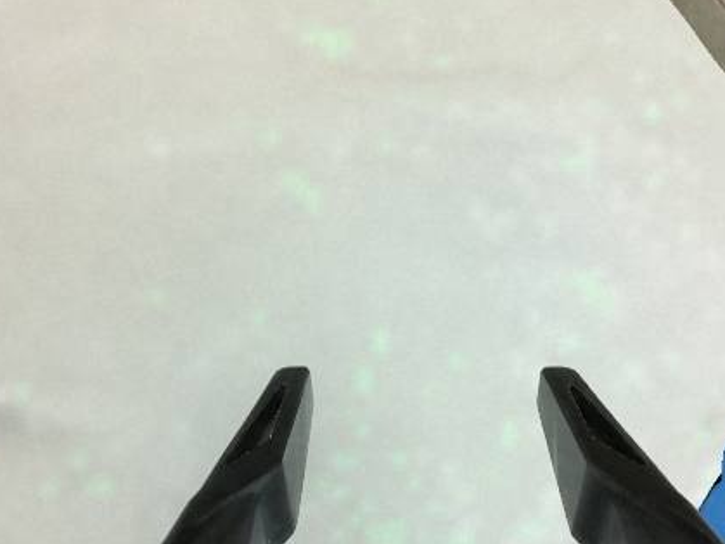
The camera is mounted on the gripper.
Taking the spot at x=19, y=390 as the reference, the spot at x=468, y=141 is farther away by 0.065 m.
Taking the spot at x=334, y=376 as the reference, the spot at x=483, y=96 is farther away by 0.049 m.
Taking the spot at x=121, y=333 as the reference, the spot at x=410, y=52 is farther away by 0.060 m.
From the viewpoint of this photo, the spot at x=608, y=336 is 0.219 m away.
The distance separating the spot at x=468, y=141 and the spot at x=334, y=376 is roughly 0.107 m.
